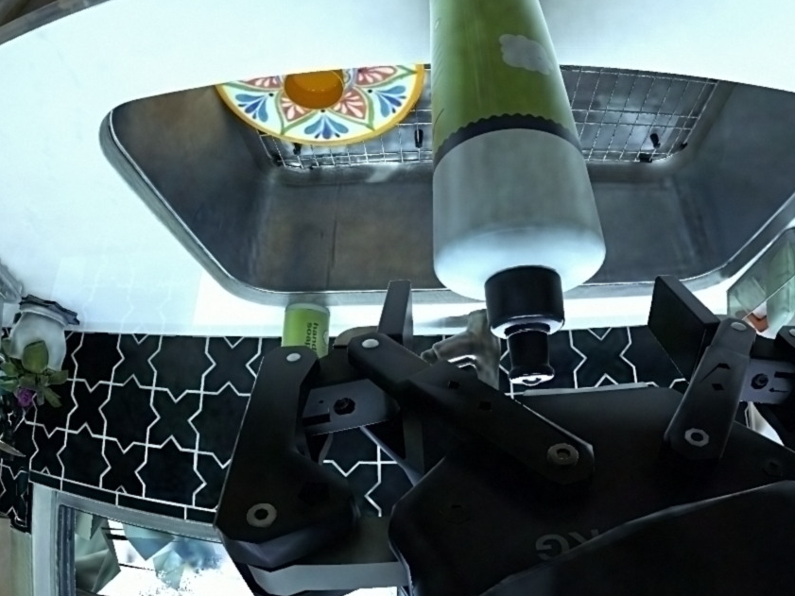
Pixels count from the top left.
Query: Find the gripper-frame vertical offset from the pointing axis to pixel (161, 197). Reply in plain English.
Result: The gripper's vertical error to pixel (161, 197), expressed in its own frame, is 31 millimeters down.
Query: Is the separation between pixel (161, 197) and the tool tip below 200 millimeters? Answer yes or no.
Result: No
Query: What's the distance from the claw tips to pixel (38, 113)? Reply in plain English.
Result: The straight-line distance between the gripper tips and pixel (38, 113) is 405 millimeters.
